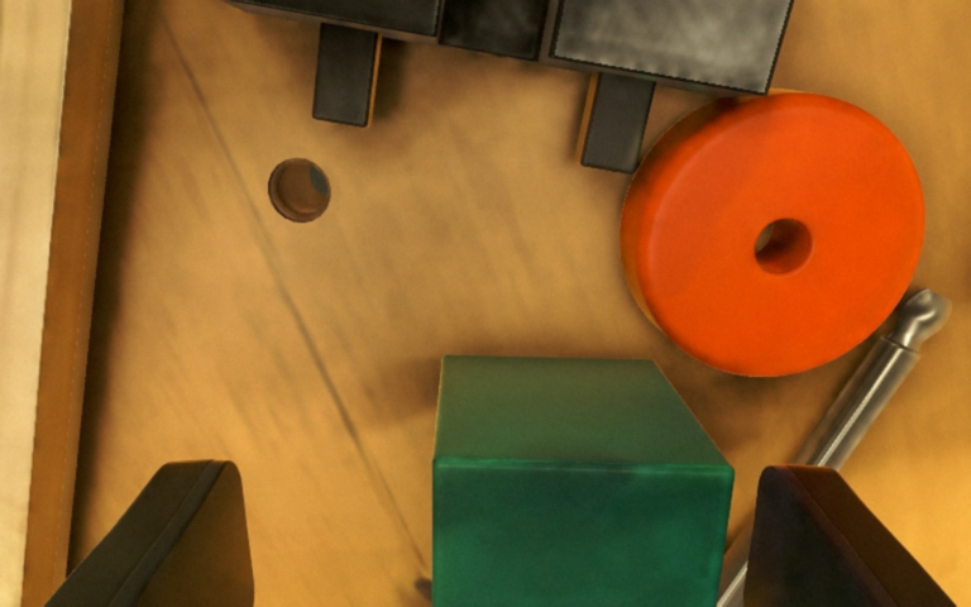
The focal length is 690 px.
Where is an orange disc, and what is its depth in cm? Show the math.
Position in the image: (807, 166)
Edge pixels: (619, 232), (924, 232)
Size in the image = 924 - 619 = 305 px
Physical size ≈ 3.8 cm
Distance from the camera = focal length × physical size / size in the image = 690 × 3.8 / 305 = 8.6 cm
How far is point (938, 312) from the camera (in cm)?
9.7
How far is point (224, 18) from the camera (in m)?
0.090
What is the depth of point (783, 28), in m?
0.076
